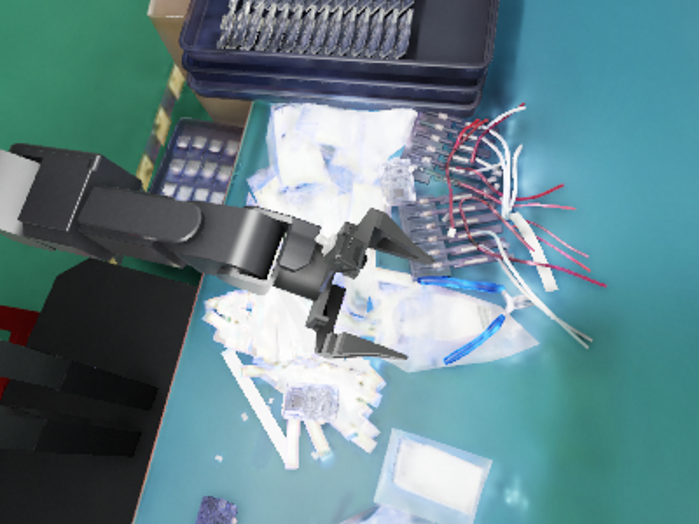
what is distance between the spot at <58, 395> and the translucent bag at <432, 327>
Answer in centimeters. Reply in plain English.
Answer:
About 97.6 cm apart.
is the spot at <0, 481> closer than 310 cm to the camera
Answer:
yep
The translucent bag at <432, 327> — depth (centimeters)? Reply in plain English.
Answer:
Somewhere near 70.3 cm.
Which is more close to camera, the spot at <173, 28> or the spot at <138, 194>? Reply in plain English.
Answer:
It's the spot at <138, 194>.
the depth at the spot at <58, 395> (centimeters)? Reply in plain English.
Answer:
132.2 cm, roughly.
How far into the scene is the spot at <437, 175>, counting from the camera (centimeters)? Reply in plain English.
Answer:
Somewhere near 75.4 cm.
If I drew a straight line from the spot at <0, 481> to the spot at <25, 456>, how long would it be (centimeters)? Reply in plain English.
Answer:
It's about 6.7 cm.
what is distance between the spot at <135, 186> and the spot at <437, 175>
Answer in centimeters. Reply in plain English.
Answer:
approx 36.1 cm
